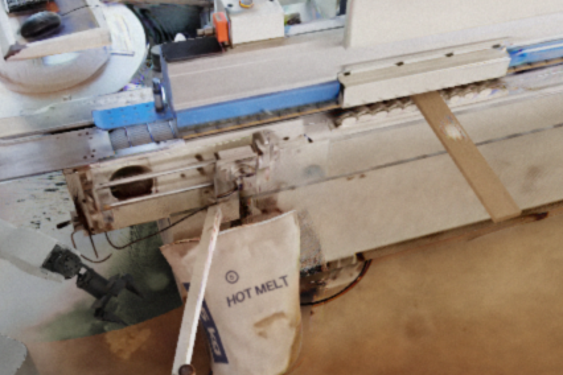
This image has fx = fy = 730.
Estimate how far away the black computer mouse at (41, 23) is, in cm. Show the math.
Actual size ≈ 10.5 cm
Edge pixels: (20, 31), (60, 17)
Size in pixels = sqrt((60 - 20)^2 + (31 - 17)^2) = 42 px
Depth = focal length * actual size / size in pixels = 730 * 10.5 / 42 = 182.5 cm
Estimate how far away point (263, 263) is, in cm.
239.8
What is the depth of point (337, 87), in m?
2.145
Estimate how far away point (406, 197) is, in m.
2.675
